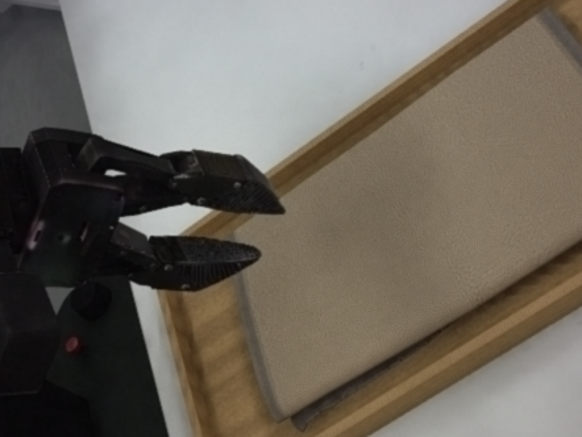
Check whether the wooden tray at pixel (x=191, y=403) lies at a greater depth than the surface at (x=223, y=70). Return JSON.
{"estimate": false}

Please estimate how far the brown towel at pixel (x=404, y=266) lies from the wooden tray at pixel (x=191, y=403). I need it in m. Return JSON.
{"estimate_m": 0.207}

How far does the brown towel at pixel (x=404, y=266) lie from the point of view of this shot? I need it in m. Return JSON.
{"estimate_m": 0.700}

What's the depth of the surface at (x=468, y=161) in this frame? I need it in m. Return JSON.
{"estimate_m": 0.713}

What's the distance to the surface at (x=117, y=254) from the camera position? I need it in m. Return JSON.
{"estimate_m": 0.590}

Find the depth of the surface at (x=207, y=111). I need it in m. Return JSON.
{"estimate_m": 0.965}

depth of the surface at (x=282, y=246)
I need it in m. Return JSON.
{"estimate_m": 0.785}

